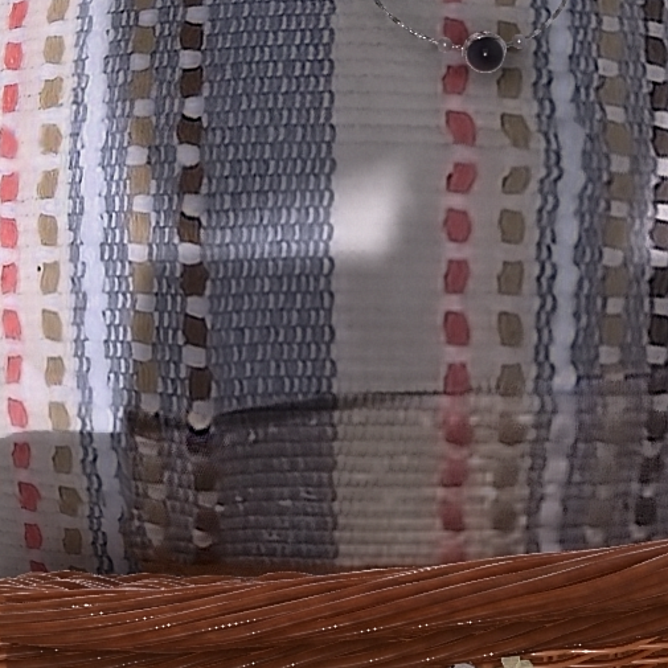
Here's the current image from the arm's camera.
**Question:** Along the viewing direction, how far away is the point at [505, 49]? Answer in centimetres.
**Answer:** 14.9 centimetres

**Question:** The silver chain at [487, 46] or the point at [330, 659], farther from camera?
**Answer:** The silver chain at [487, 46]

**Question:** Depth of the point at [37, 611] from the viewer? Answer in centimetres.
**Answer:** 11.5 centimetres

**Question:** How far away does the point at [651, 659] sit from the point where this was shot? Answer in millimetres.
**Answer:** 165 millimetres

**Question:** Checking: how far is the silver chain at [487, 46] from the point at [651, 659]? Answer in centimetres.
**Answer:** 18.0 centimetres

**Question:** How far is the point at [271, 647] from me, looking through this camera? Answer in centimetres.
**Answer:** 11.5 centimetres

